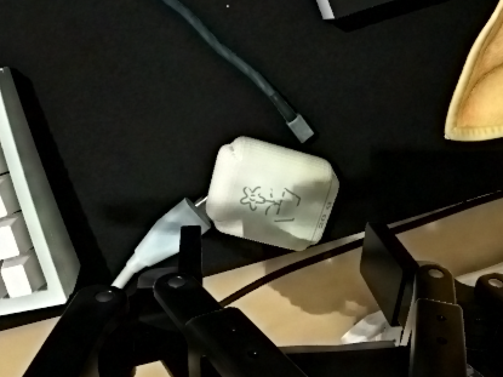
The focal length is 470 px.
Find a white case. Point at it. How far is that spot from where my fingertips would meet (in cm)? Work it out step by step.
Where the fingertips would meet: pixel (282, 241), depth ≈ 17.1 cm
White case: pixel (273, 194), depth ≈ 20.5 cm
Forward = object depth − fingertip depth = 20.5 − 17.1 = 3.4 cm
Right of the fingertips ≈ 0.3 cm
Down from the fingertips ≈ -2.1 cm
Total distance = √(forward² + right² + down²) = √(3.4² + 0.3² + (-2.1)²) = 4.0 cm
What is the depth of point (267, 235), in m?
0.21
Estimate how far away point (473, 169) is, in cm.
21.8
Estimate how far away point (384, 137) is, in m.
0.21
